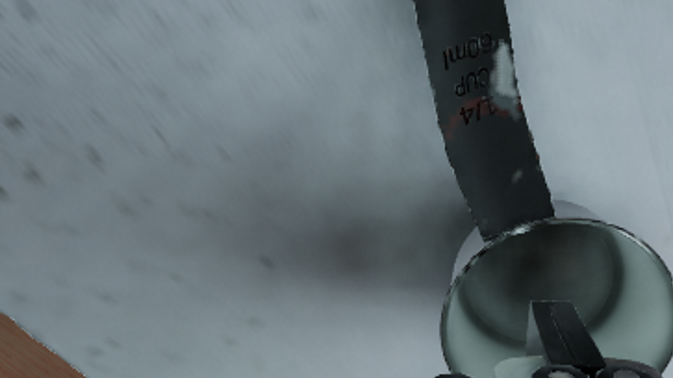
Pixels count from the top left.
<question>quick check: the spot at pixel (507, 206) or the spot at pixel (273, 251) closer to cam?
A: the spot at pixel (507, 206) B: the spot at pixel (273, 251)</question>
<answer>A</answer>
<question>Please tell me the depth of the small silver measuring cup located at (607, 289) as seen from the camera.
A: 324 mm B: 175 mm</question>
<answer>B</answer>
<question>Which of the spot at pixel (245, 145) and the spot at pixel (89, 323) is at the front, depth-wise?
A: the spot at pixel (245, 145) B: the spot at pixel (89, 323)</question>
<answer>A</answer>
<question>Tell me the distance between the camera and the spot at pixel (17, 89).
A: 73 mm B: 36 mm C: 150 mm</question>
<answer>C</answer>
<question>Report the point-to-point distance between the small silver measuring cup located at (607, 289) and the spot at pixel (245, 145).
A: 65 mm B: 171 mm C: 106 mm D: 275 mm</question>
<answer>C</answer>
